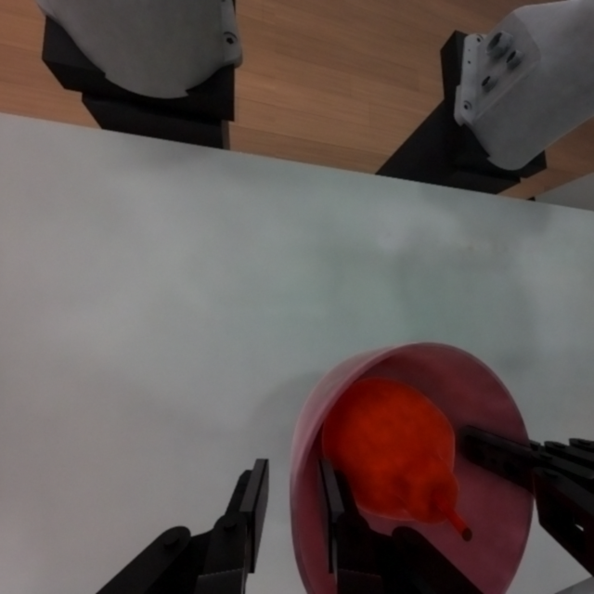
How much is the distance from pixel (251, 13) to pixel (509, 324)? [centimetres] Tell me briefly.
Around 174.9 centimeters, point to point.

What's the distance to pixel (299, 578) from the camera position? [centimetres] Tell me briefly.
Looks like 24.0 centimeters.

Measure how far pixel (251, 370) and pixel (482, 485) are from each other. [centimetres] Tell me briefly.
roughly 20.7 centimeters

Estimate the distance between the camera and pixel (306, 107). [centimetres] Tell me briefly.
Maybe 114.7 centimeters.

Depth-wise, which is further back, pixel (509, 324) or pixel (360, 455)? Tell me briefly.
Pixel (509, 324).

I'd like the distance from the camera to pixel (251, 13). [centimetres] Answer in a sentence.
The camera is 112.0 centimeters from pixel (251, 13).

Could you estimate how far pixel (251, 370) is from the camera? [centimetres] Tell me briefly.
Looks like 24.9 centimeters.

